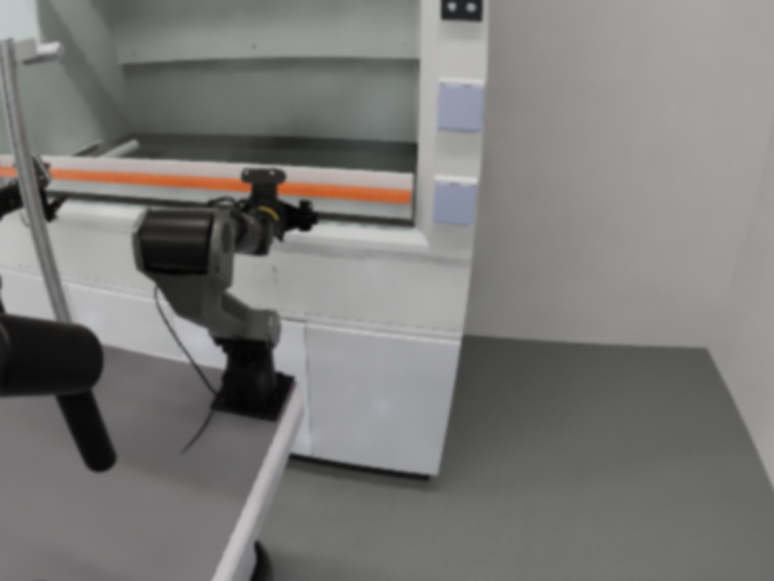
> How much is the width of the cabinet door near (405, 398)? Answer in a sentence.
Edge to edge, the cabinet door near (405, 398) spans about 0.37 meters.
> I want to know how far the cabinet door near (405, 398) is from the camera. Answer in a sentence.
Relative to the camera, the cabinet door near (405, 398) sits at a depth of 1.26 meters.
